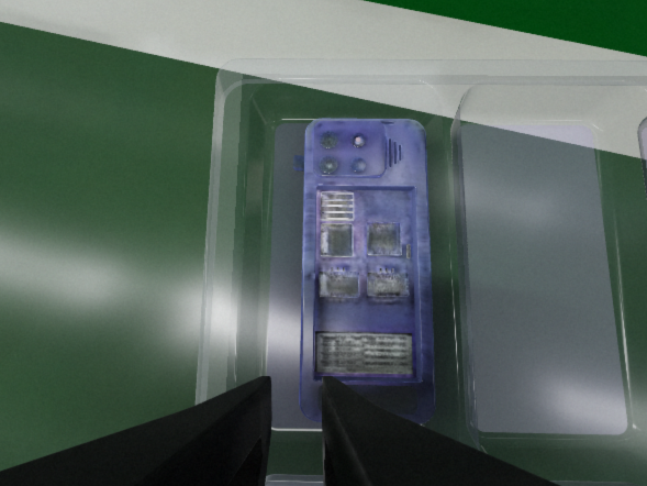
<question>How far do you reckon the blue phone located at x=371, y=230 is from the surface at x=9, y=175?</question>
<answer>My estimate is 180 millimetres.</answer>
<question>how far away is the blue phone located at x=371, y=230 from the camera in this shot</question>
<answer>133 millimetres or so.</answer>
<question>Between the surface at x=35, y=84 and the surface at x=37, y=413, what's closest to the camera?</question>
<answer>The surface at x=37, y=413 is nearer.</answer>
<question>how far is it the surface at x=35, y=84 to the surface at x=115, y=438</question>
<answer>About 204 millimetres, straight-line.</answer>
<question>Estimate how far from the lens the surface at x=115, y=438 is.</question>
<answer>Looks like 31 millimetres.</answer>
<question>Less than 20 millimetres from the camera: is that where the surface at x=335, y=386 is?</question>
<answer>Nope</answer>
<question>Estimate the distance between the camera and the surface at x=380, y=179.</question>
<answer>Depth: 132 millimetres.</answer>
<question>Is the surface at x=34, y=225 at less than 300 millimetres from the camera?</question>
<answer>Yep</answer>
